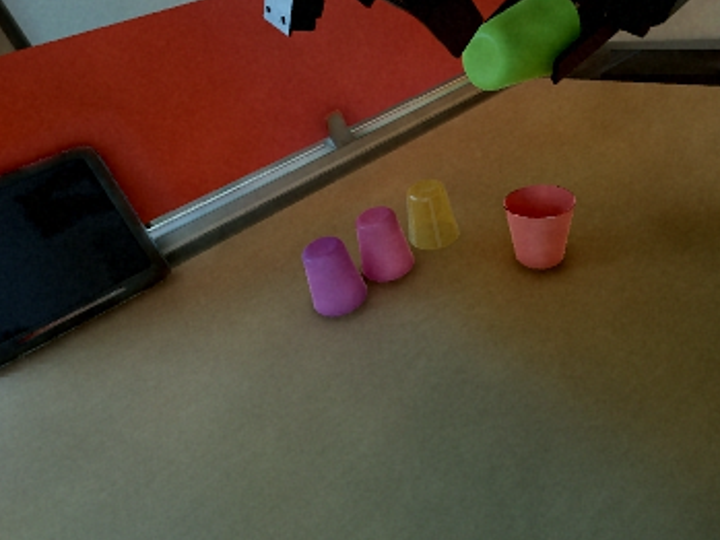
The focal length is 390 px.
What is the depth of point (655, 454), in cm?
28.6
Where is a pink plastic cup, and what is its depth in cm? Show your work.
Pixel: (372, 227)
Edges: (374, 208), (392, 280)
Apparent span = sqrt((392 - 374)^2 + (280 - 208)^2) = 74 px
Actual span ≈ 9.9 cm
Distance from the camera = focal length * actual span / apparent span = 390 * 9.9 / 74 = 52.2 cm
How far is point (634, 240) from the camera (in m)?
0.471
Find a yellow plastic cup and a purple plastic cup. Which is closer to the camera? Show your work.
Yellow plastic cup: at (430, 209), depth ≈ 52.6 cm
Purple plastic cup: at (326, 279), depth ≈ 46.7 cm
Comparison: 46.7 < 52.6
Closer: purple plastic cup
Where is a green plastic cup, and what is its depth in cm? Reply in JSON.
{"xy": [498, 48], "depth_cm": 31.8}
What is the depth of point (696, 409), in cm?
30.4
